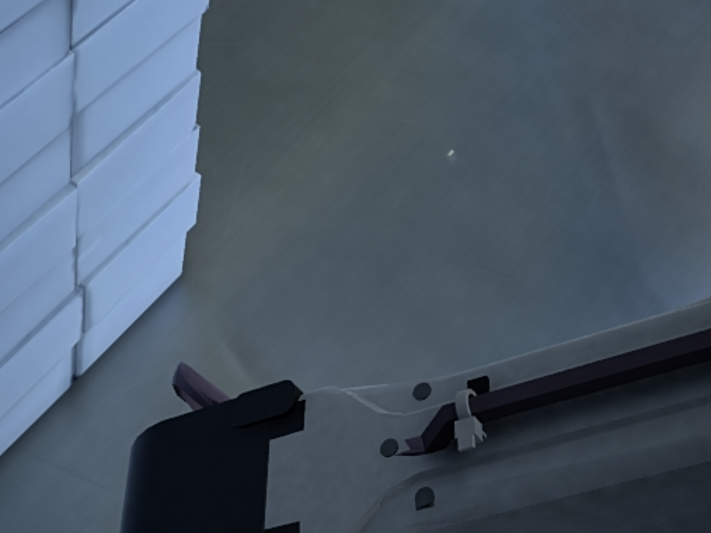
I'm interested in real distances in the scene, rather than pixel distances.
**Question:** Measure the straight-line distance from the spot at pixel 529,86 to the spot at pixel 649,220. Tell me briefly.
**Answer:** Around 13.4 cm.

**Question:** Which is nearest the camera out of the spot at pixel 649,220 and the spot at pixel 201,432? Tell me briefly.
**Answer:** The spot at pixel 201,432 is closer to the camera.

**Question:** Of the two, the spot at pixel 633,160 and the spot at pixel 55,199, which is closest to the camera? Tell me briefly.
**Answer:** Should be the spot at pixel 55,199.

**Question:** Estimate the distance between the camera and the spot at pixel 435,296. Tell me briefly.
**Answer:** The depth is 82.9 cm.

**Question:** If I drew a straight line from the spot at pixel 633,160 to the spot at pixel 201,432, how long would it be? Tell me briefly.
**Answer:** Just about 59.3 cm.

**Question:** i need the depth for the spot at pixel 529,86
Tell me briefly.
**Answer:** Around 96.1 cm.

